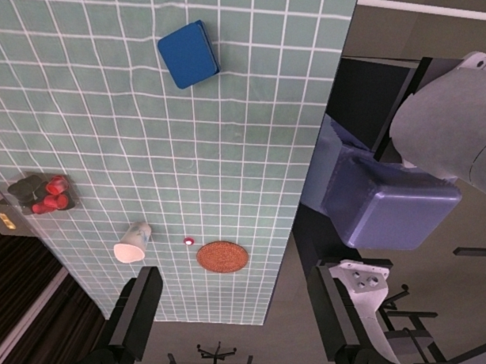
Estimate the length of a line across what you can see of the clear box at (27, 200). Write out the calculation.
True span: about 14.7 cm
Edge pixels: (13, 176), (49, 237)
Span in pixels = sqrt((49 - 13)^2 + (237 - 176)^2) = 71 px
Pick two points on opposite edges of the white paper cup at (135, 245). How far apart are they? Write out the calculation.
True span: about 6.3 cm
Edge pixels: (124, 235), (144, 252)
Span in pixels = sqrt((144 - 124)^2 + (252 - 235)^2) = 26 px
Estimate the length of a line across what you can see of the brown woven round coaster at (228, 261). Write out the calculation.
True span: about 15.5 cm
Edge pixels: (196, 256), (248, 256)
Span in pixels = 248 - 196 = 52 px
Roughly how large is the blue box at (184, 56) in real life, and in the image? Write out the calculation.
True span: about 7.2 cm
Edge pixels: (166, 65), (212, 44)
Span in pixels = sqrt((212 - 166)^2 + (65 - 44)^2) = 51 px
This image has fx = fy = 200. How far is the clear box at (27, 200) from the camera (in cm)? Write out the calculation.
Distance = focal length * true span / span in pixels = 200 * 14.7 / 71 = 41.4 cm
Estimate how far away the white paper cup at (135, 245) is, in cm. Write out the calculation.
Distance = focal length * true span / span in pixels = 200 * 6.3 / 26 = 48.5 cm
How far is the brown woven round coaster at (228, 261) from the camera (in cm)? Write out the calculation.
Distance = focal length * true span / span in pixels = 200 * 15.5 / 52 = 59.6 cm
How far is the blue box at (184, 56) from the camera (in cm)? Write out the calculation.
Distance = focal length * true span / span in pixels = 200 * 7.2 / 51 = 28.2 cm
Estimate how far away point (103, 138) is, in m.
0.39
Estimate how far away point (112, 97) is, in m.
0.35
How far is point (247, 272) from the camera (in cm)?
66.4
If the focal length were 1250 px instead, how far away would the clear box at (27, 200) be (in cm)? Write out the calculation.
Distance = focal length * true span / span in pixels = 1250 * 14.7 / 71 = 258.8 cm
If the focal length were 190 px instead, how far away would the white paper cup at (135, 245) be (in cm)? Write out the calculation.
Distance = focal length * true span / span in pixels = 190 * 6.3 / 26 = 46.0 cm
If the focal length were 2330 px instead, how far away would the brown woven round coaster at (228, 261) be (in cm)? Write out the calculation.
Distance = focal length * true span / span in pixels = 2330 * 15.5 / 52 = 694.5 cm
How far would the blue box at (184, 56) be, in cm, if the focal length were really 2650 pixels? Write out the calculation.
Distance = focal length * true span / span in pixels = 2650 * 7.2 / 51 = 374.1 cm
